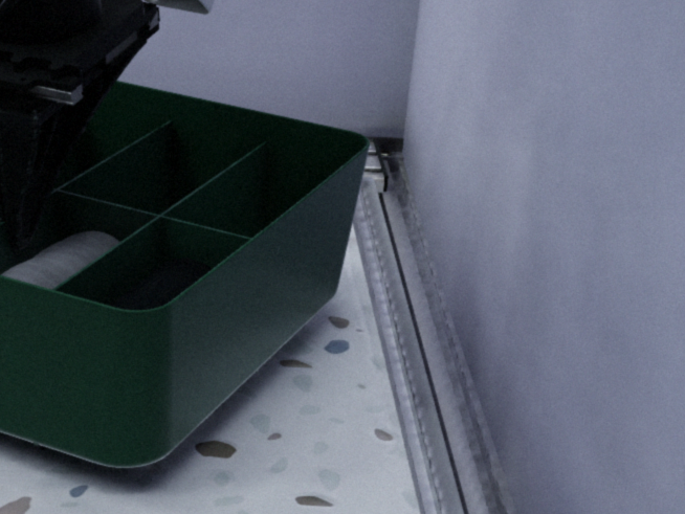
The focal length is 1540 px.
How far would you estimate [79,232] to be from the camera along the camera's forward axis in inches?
30.36

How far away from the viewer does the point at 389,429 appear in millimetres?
753

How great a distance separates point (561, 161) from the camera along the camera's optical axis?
2.316 ft

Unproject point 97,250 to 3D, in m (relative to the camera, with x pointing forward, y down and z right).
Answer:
(0.744, -0.003, -0.118)

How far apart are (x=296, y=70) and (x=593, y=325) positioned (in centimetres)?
50.9

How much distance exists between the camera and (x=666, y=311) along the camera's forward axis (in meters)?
0.559

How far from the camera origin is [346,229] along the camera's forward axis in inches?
31.92

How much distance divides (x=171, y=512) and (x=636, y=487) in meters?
0.211

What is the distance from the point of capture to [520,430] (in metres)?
0.754

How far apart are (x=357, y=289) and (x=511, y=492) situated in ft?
0.563

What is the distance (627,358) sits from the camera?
59.9 centimetres

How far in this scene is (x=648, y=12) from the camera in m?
0.597

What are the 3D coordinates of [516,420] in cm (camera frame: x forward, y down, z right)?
(76.1, 8.0, 8.6)

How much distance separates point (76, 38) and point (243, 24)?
15.55 inches

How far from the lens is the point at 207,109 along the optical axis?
851 mm

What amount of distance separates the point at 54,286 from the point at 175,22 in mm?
417

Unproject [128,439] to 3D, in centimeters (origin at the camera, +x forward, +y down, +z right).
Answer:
(66.4, 7.9, -9.3)
